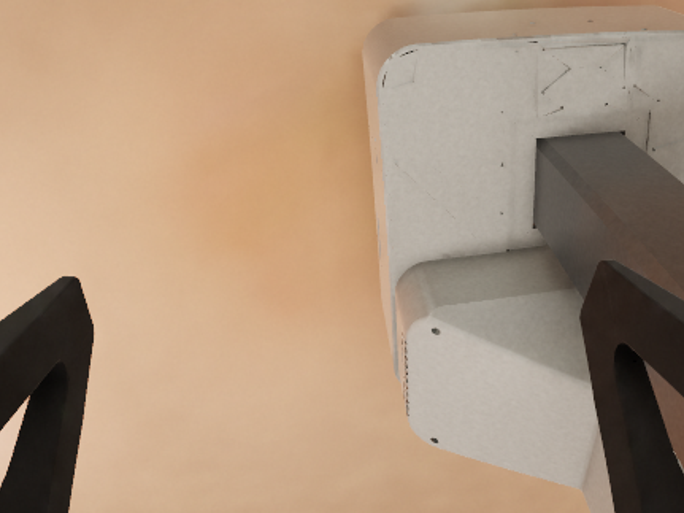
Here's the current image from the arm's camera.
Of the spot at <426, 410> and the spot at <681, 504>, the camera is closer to the spot at <681, 504>.
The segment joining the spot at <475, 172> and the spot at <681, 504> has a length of 26.7 in.
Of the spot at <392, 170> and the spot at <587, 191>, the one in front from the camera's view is the spot at <587, 191>.
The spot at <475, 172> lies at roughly 29.2 in from the camera.
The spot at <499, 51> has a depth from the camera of 26.4 in.
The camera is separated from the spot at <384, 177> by 29.1 in.
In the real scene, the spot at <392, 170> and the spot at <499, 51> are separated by 7.3 in, point to point.
